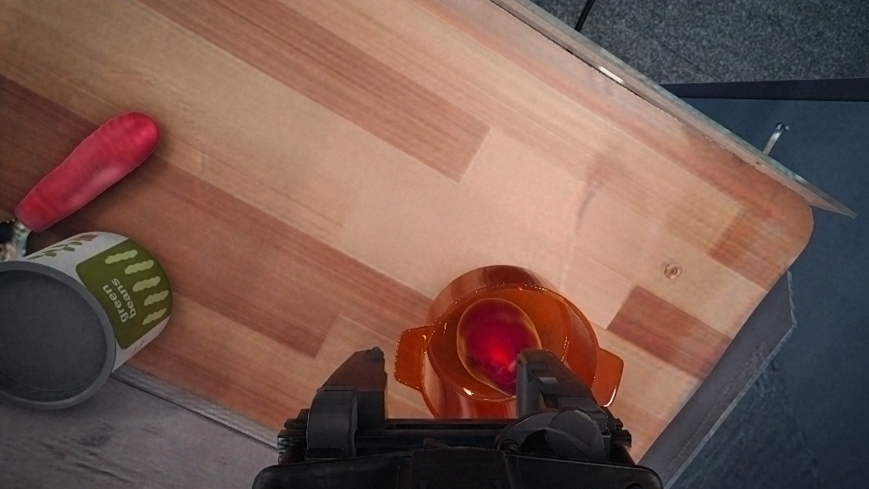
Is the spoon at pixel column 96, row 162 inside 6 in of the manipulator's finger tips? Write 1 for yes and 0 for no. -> 0
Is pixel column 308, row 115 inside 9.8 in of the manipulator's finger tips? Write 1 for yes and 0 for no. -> 1
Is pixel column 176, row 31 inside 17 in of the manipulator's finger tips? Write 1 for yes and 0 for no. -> 1
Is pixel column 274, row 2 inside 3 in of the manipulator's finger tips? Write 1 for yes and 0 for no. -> 0
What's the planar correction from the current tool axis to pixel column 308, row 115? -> left by 2.5 in, up by 3.9 in
